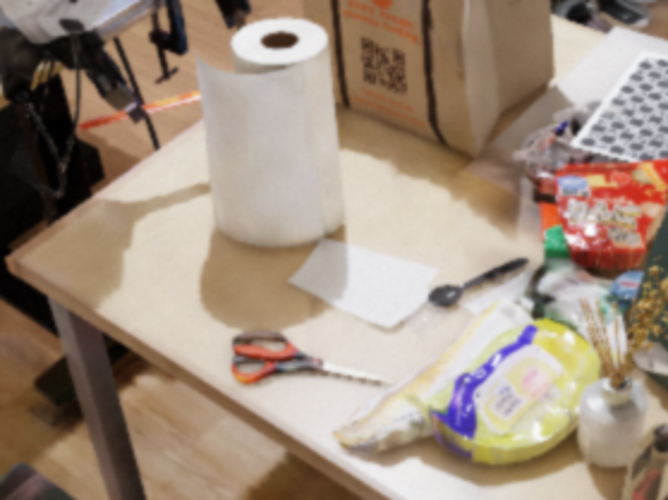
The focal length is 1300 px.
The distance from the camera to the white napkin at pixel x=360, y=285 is 1.63 m.
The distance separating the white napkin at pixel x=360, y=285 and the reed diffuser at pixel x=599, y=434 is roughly 0.39 m.
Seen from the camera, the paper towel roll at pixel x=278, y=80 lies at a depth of 1.52 m.
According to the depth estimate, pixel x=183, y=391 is 2.54 m from the camera.
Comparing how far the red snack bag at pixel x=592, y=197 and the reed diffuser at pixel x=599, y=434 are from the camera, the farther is the red snack bag.
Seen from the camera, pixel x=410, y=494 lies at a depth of 1.40 m.
